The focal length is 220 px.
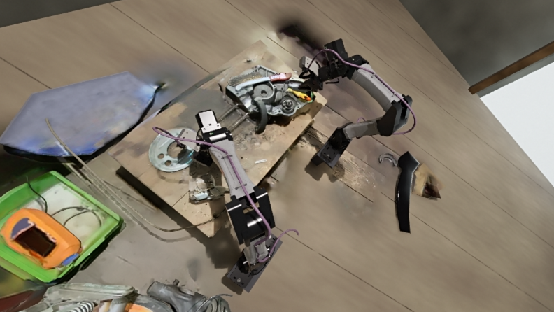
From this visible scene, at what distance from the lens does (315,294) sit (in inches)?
44.65

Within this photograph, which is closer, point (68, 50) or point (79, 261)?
point (79, 261)

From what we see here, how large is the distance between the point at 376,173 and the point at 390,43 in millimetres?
1262

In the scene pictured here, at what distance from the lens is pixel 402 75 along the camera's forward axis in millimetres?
1766

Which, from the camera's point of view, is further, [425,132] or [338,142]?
[425,132]

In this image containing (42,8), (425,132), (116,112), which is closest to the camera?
(116,112)

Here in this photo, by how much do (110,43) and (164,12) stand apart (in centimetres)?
35.0

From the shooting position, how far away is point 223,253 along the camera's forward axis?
1105mm

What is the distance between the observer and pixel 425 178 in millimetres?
1504

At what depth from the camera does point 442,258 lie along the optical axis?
4.441ft

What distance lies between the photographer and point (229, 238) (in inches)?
44.41

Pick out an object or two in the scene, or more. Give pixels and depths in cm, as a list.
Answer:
- orange plastic casing [43,234]: 95.1 cm
- black curved bar [404,179]: 139.2 cm
- green plastic crate [106,219]: 104.7 cm
- blue sheet [109,114]: 108.4 cm

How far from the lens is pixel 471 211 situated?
152.6cm

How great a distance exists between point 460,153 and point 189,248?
2.09 meters

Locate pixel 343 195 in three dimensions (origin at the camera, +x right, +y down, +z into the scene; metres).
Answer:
(0.428, 0.245, 1.325)

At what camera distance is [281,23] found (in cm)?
160.1

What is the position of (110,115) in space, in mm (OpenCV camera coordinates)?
(-709, -178, 1083)

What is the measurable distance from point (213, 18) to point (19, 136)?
1099 millimetres
